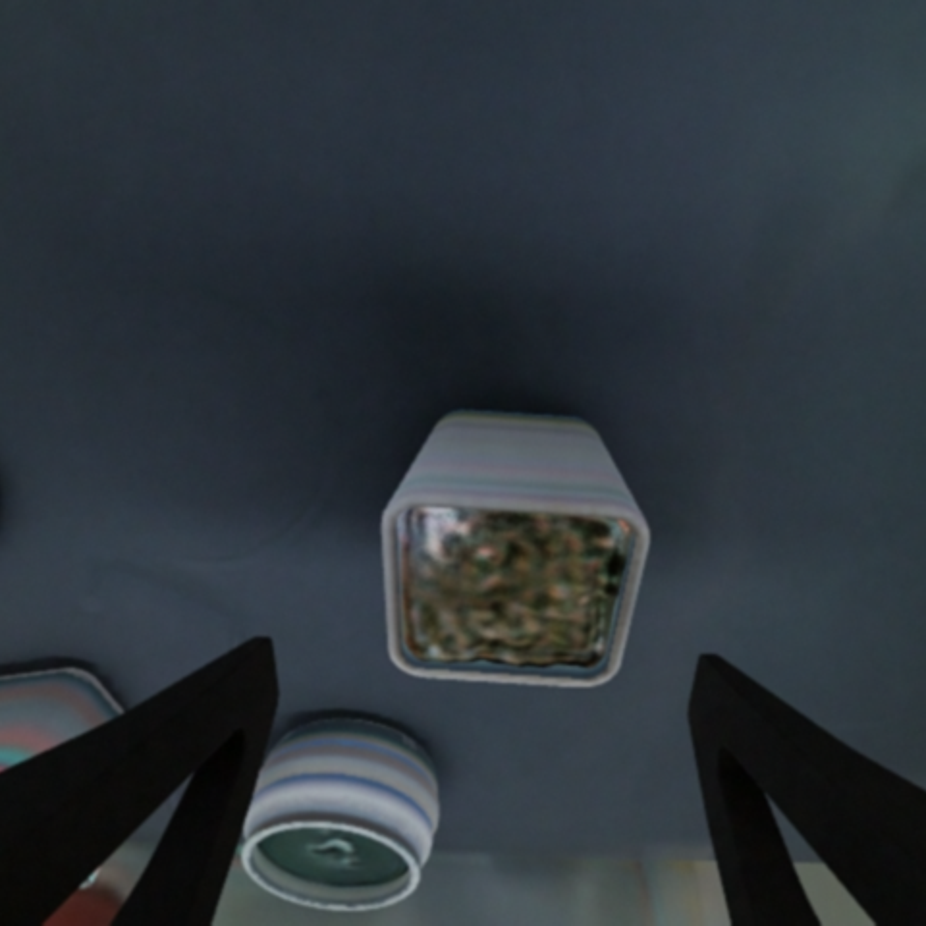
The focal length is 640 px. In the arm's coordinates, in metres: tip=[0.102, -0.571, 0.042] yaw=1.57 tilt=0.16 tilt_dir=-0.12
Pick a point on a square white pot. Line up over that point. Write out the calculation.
Square white pot: pixel (483, 550)
Spot straight below the gripper: (490, 588)
Error right in the image ≈ -0.002 m
Error up in the image ≈ 0.009 m
Image right, in the arm's axes = (cos(yaw), sin(yaw)) = (cos(1.57), sin(1.57)) = (0.001, 1.000)
Image up, in the arm's axes = (-sin(yaw), cos(yaw)) = (-1.000, 0.001)
Move = error right * image right + error up * image up = -0.002 * (0.001, 1.000) + 0.009 * (-1.000, 0.001) = (-0.009, -0.002) m
New position = tip + move = (0.102, -0.571) + (-0.009, -0.002) = (0.093, -0.573) m
Length of the move = sqrt((-0.009)^2 + (-0.002)^2) = 0.009 m
Lined up already (within 0.02 m)? 0.009 < 0.02, so yes
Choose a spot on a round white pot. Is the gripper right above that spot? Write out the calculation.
Round white pot: pixel (381, 818)
Spot straight below the gripper: (490, 588)
Error right in the image ≈ -0.031 m
Error up in the image ≈ -0.108 m
Image right, in the arm's axes = (cos(yaw), sin(yaw)) = (cos(1.57), sin(1.57)) = (0.001, 1.000)
Image up, in the arm's axes = (-sin(yaw), cos(yaw)) = (-1.000, 0.001)
Move = error right * image right + error up * image up = -0.031 * (0.001, 1.000) + (-0.108) * (-1.000, 0.001) = (0.108, -0.031) m
New position = tip + move = (0.102, -0.571) + (0.108, -0.031) = (0.210, -0.602) m
Length of the move = sqrt(0.108^2 + (-0.031)^2) = 0.112 m
Lined up (within 0.02 m)? 0.112 >= 0.02, so no
